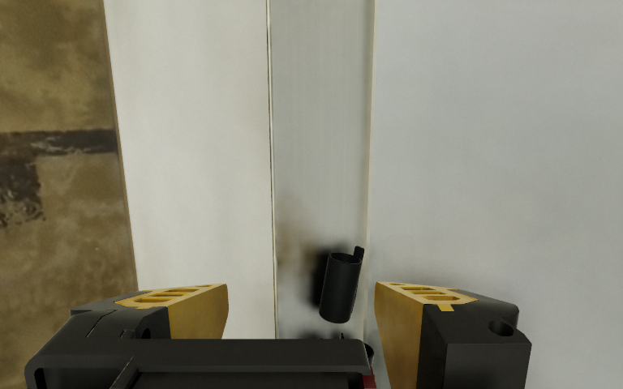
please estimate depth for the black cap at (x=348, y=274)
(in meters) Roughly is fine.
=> 0.17 meters, roughly.
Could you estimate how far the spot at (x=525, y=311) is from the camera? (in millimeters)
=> Depth: 130 millimeters.
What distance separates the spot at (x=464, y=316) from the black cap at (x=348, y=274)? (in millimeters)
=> Looks like 78 millimeters.
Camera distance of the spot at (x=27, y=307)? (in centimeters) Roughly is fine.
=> That's 81 centimeters.
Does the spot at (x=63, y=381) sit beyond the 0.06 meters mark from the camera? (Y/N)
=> Y
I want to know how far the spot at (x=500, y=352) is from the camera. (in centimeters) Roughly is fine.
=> I'd estimate 9 centimeters.
